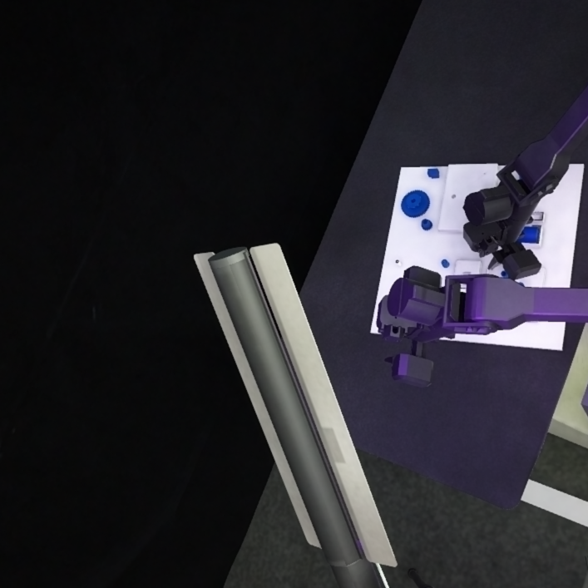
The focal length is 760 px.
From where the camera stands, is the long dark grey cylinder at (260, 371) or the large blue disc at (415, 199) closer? The long dark grey cylinder.
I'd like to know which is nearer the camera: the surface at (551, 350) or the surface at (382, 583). The surface at (551, 350).
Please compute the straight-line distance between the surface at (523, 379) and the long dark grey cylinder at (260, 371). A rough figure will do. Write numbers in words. Eighty-two centimetres.
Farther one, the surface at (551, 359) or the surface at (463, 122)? The surface at (463, 122).
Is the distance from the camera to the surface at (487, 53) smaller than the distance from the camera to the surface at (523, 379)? No.
